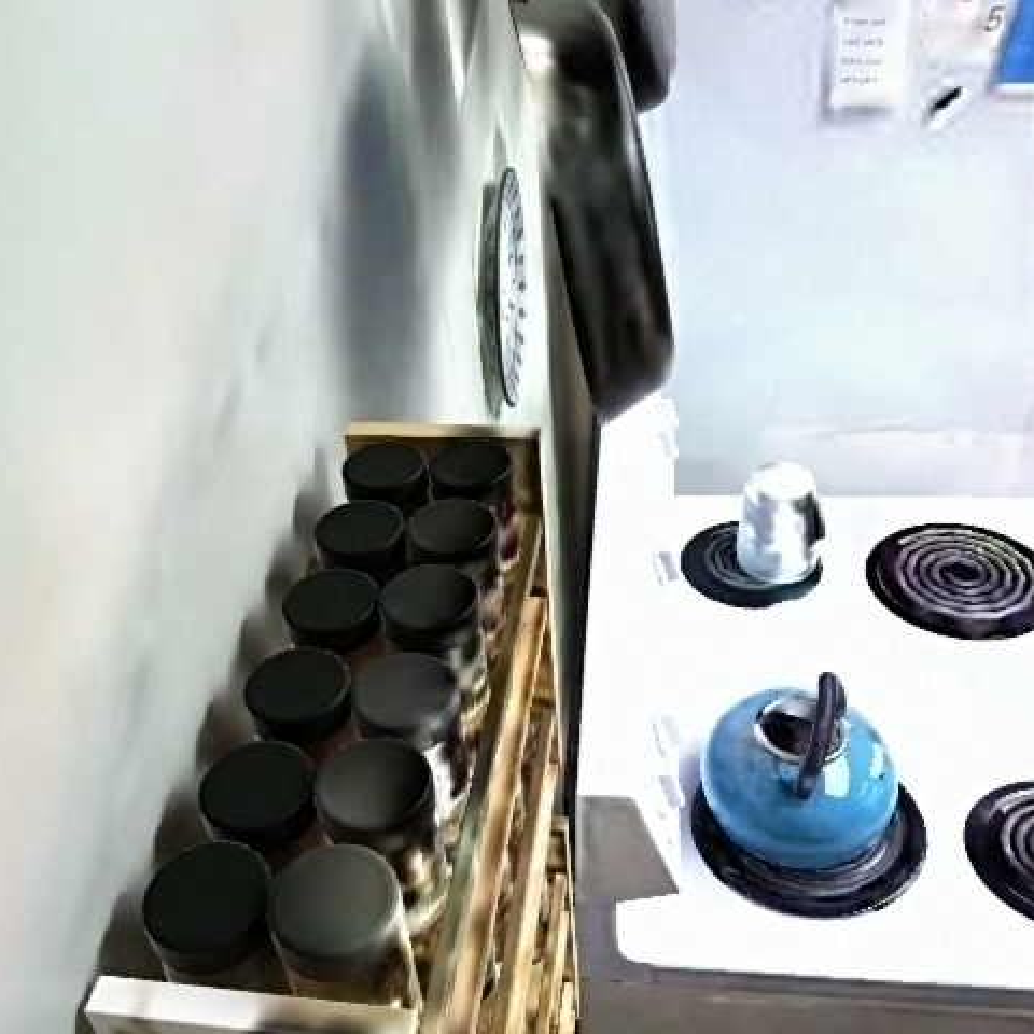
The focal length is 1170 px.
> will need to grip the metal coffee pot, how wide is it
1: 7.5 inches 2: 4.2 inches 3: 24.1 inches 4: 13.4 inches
2
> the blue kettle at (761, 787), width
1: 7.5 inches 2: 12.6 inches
1
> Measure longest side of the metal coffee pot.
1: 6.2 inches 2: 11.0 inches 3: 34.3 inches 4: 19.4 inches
1
